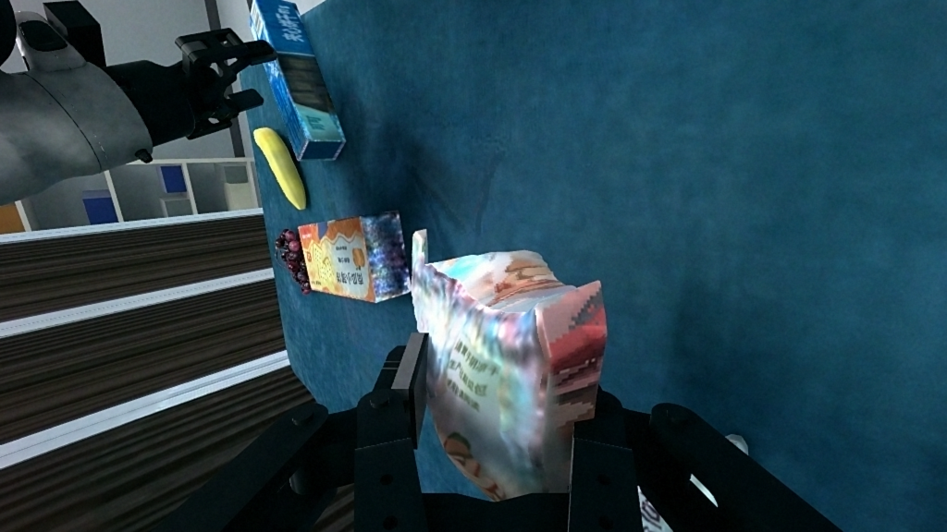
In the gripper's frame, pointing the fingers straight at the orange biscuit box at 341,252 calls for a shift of 6.5 inches to the left and 1.9 inches down.
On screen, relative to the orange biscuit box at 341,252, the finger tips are lower.
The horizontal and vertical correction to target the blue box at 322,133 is 7.6 inches to the left and 3.5 inches up.
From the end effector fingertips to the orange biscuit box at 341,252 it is 14.1 inches.
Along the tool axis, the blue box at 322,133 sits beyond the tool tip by 14.5 inches.
